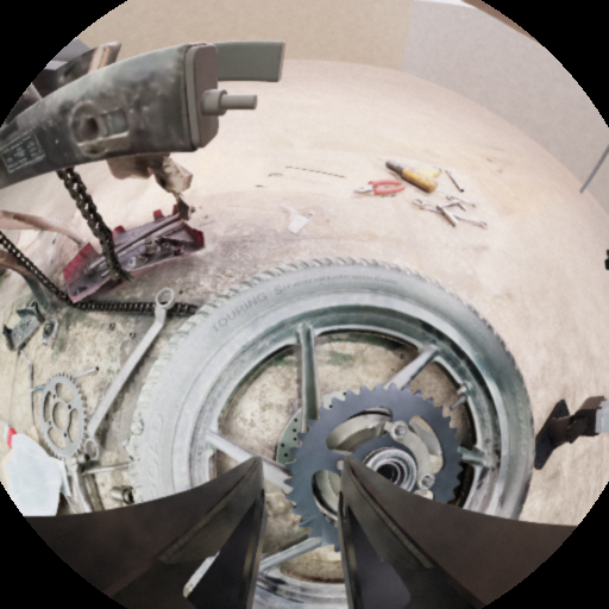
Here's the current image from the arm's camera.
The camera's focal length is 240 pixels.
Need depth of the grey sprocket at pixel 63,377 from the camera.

0.325 m

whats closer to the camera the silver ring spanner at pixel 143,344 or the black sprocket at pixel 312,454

the black sprocket

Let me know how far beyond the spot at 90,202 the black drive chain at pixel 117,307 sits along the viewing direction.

0.236 m

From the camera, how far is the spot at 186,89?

0.065 m

